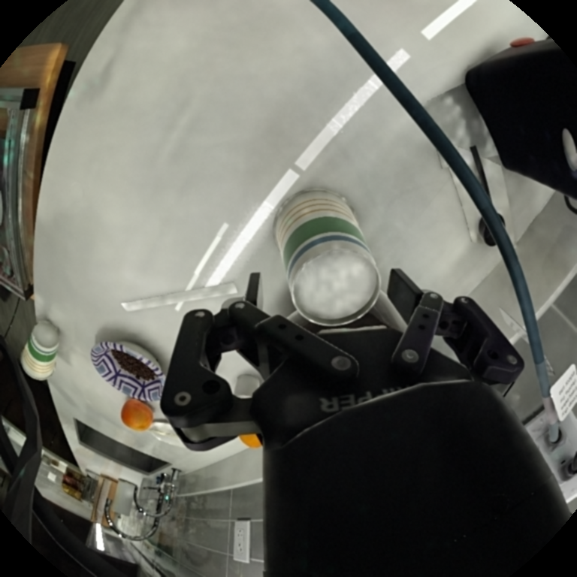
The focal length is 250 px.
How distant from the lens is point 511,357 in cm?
7.1

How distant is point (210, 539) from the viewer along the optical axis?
440mm

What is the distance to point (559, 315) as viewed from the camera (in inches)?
6.88

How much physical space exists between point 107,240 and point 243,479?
59.9 cm

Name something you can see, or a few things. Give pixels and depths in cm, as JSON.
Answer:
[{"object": "patterned bowl", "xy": [134, 385], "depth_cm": 37.9}, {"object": "white straw", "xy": [136, 306], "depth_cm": 29.9}, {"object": "paper cup", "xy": [45, 342], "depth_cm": 29.4}, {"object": "apple", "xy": [137, 421], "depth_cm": 40.1}]

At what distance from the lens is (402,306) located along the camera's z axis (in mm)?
143

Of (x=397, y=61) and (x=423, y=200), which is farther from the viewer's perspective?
(x=423, y=200)

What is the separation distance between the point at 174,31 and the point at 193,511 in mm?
1171

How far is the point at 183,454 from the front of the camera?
2.051 ft

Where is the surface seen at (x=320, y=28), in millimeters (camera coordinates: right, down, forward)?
(29, -238, 139)

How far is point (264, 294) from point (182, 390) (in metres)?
0.227

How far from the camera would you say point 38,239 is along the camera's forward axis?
0.770 feet

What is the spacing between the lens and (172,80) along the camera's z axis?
0.528 feet

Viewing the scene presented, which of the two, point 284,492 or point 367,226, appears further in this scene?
point 367,226

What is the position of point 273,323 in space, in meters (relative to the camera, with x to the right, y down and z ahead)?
(-0.006, 0.013, 0.095)

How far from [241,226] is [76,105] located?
256 mm

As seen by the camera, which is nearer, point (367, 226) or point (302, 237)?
point (302, 237)

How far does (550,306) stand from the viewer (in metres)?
0.191
